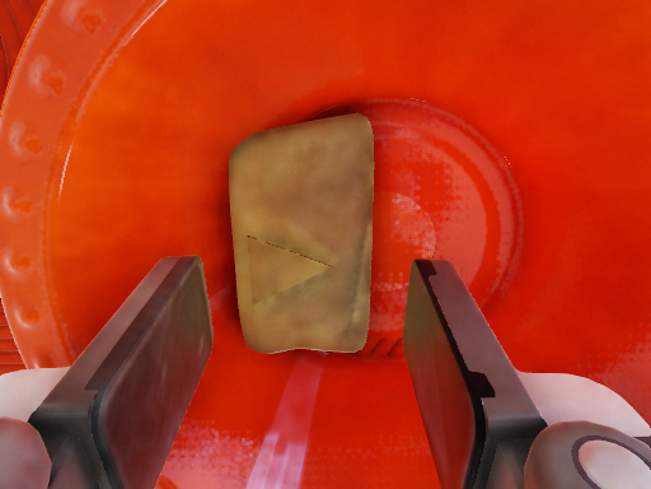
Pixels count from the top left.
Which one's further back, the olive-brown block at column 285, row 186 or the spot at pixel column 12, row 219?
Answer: The olive-brown block at column 285, row 186.
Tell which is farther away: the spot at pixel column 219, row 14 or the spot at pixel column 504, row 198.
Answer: The spot at pixel column 504, row 198.
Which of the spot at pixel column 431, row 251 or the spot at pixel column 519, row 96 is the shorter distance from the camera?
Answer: The spot at pixel column 519, row 96.
